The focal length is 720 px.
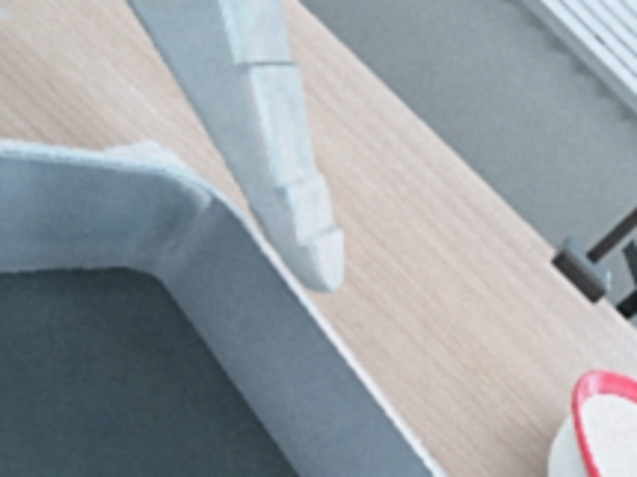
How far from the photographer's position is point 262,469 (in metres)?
0.161

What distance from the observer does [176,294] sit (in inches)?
7.47

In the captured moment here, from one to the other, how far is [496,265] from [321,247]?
0.864 ft

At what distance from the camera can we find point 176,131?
26.1 cm

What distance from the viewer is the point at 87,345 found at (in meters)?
0.160

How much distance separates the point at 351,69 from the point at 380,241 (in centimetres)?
20.6

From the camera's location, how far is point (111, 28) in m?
0.291

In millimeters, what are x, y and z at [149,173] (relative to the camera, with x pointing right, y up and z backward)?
(-36, 15, -180)

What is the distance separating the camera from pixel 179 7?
0.397 feet

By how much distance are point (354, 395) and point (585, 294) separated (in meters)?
0.321

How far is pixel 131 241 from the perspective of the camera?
0.187 m

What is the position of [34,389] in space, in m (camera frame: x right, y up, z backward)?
(-0.049, -0.028, -0.144)

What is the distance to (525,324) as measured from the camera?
0.336 m

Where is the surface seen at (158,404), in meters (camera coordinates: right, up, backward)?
(-0.030, -0.034, -0.158)

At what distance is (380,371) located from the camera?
0.225 meters
